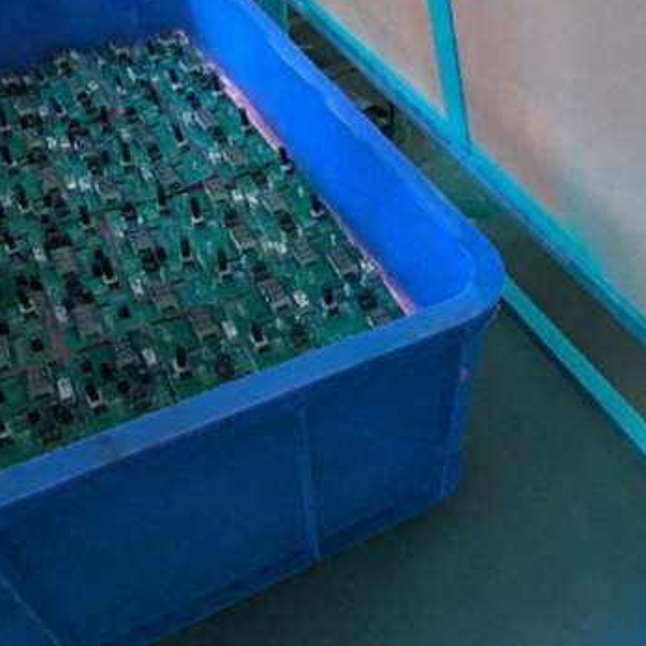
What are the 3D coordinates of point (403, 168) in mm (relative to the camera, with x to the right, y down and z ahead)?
(51, -97, 464)

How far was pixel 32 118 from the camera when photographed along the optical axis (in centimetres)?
72.0

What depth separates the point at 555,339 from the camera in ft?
1.98

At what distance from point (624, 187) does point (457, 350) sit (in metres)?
0.14

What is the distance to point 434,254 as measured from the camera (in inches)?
17.42

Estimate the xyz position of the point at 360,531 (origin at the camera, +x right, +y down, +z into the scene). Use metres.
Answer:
(0.026, 0.139, 0.500)

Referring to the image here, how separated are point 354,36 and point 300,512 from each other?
48.8cm

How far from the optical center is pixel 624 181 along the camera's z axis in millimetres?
418

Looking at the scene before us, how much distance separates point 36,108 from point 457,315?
0.53 metres

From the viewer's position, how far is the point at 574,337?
139.8 cm

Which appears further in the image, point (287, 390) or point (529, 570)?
point (529, 570)

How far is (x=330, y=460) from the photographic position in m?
0.43

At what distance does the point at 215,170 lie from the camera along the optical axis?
2.098ft

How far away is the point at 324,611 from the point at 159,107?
0.46m

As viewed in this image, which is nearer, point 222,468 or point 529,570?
point 222,468

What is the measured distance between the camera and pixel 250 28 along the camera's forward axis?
62.1cm
